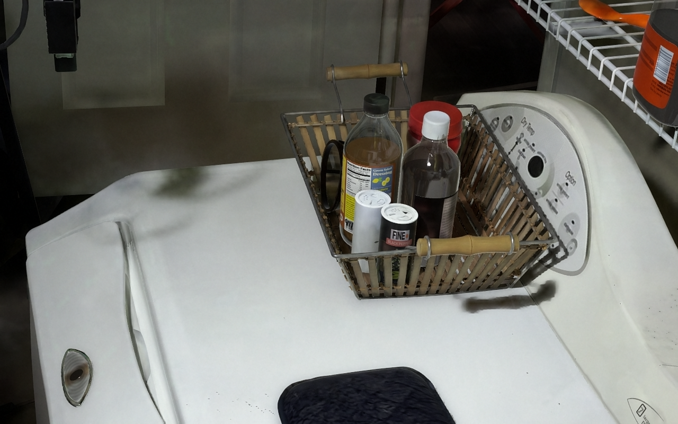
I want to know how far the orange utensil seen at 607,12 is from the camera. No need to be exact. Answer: Approx. 1.5 m
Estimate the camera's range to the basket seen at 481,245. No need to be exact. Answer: Approx. 1.4 m
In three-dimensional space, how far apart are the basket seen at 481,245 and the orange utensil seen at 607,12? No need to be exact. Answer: Approx. 0.3 m
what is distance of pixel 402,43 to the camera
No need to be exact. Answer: Approx. 3.0 m
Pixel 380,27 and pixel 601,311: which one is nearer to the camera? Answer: Pixel 601,311
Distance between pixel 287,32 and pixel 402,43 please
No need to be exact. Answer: Approx. 0.3 m
